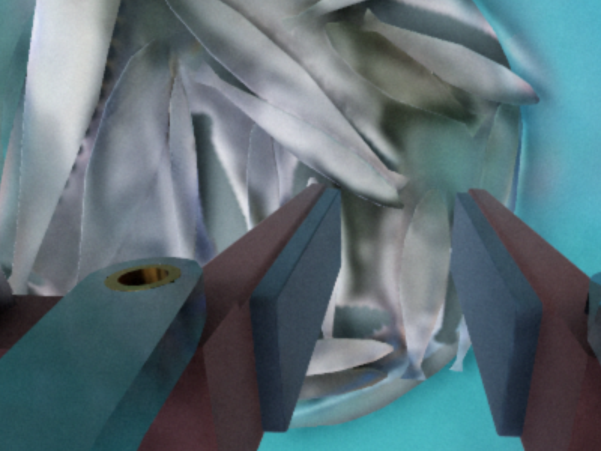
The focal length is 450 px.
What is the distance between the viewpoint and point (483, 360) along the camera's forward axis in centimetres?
6.2

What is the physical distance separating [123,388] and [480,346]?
0.177 feet

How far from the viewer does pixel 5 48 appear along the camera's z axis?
0.206 metres

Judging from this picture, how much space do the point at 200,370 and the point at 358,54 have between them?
13.8 centimetres

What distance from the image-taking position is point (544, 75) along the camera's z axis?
137mm

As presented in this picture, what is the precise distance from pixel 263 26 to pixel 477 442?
16.7 cm

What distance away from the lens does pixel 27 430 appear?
0.082 feet

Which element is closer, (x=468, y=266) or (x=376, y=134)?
(x=468, y=266)

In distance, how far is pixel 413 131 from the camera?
16.4 cm

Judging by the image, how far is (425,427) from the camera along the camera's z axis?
6.87 inches

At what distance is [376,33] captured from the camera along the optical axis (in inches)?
6.08

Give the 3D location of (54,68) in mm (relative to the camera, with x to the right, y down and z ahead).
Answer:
(-70, -46, 162)

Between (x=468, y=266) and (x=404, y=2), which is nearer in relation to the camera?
(x=468, y=266)

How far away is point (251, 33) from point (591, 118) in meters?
0.110

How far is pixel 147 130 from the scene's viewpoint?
0.579 feet

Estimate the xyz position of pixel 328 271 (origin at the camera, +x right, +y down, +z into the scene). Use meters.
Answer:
(0.007, 0.010, 0.090)

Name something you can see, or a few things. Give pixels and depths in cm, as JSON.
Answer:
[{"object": "small silver fish", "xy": [62, 66], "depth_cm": 16.2}]
